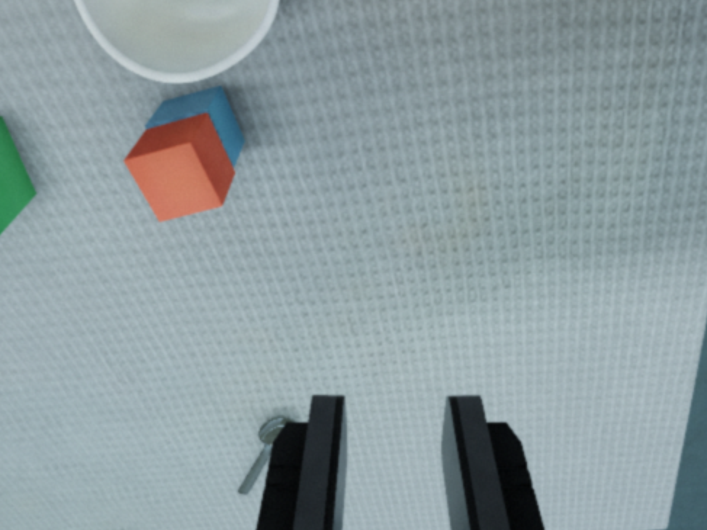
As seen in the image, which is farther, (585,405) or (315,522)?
(585,405)

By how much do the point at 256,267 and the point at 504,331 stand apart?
0.185 m

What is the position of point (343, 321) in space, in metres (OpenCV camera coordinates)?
(-0.007, 0.041, 0.432)

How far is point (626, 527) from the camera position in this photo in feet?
1.935

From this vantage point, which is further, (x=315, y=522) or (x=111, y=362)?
(x=111, y=362)

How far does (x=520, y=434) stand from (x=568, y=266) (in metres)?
0.180

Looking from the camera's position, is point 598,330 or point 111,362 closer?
point 598,330

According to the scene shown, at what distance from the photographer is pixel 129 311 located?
1.417 ft

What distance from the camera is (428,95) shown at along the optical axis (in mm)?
330

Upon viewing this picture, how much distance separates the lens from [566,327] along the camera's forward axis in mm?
430

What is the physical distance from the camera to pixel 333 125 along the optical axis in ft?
1.124

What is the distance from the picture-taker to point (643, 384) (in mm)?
464

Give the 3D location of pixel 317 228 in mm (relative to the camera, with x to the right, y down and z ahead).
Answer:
(-23, -23, 385)

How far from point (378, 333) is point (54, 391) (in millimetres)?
266

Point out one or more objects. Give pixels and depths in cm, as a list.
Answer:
- spoon [267, 439]: 50.8 cm
- orange block [176, 159]: 28.2 cm
- blue block [222, 109]: 32.5 cm

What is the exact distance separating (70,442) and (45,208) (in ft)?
0.794

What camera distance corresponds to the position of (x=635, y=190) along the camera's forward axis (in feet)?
1.186

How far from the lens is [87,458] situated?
53.8 cm
